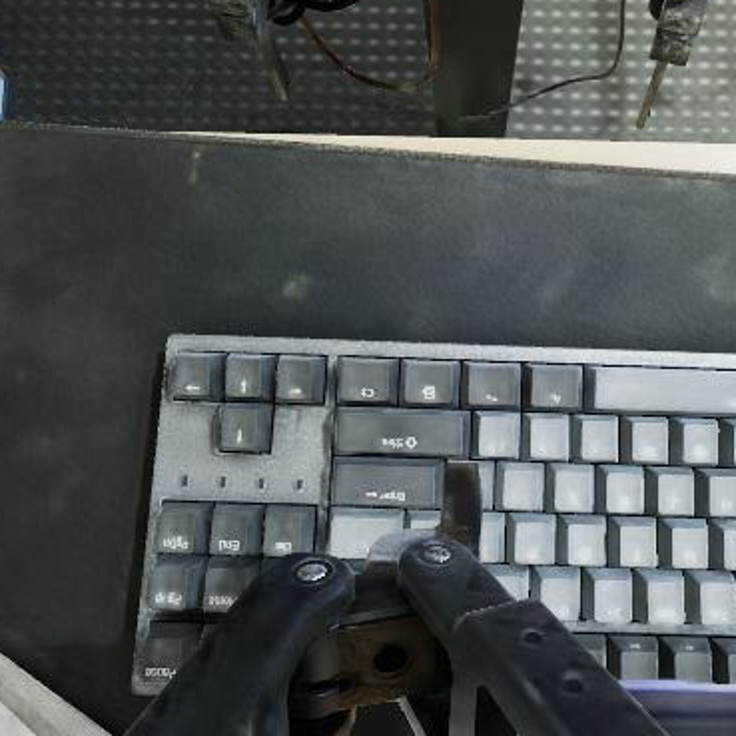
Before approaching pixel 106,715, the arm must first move 17.6 cm left and 13.9 cm down.
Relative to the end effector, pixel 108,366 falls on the left.
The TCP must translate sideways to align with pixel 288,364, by 10.1 cm left.
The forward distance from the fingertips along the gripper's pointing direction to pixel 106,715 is 9.6 cm.
